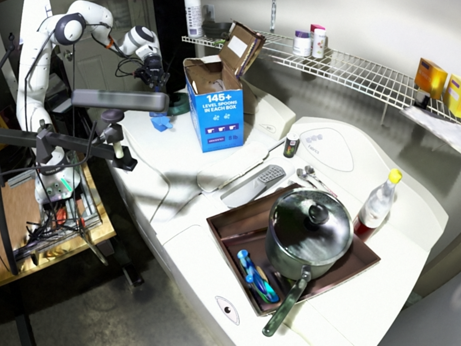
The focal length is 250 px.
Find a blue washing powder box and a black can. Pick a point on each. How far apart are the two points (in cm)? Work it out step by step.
Blue washing powder box: at (212, 81), depth ≈ 105.3 cm
Black can: at (291, 145), depth ≈ 81.7 cm
Offset in the image plane ≈ 38.0 cm
Depth offset = 105.3 − 81.7 = 23.6 cm
Total distance = √(offset in the image plane² + depth offset²) = √(38.0² + 23.6²) = 44.7 cm
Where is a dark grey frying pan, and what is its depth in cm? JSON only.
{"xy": [218, 30], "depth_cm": 104.1}
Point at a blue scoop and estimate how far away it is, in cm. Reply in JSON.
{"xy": [164, 121], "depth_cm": 108.7}
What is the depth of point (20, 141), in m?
0.484
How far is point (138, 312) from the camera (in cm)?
123.3
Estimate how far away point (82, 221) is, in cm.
80.0
